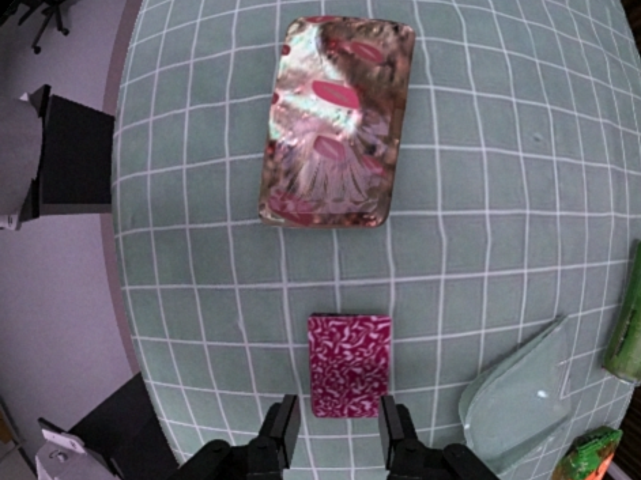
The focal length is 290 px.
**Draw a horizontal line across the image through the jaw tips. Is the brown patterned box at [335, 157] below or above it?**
above

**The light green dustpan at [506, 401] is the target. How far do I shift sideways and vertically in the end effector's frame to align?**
right by 15.4 cm / down by 6.4 cm

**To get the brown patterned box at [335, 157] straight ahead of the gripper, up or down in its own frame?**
up

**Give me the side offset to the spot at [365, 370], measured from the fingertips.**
right by 1.7 cm

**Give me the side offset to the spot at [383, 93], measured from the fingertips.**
right by 2.6 cm

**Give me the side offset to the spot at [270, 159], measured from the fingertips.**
left by 4.1 cm

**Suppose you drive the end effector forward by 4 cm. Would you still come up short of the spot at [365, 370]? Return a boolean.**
true

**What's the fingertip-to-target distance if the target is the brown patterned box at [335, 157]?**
14.3 cm

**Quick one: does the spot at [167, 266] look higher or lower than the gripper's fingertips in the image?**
higher

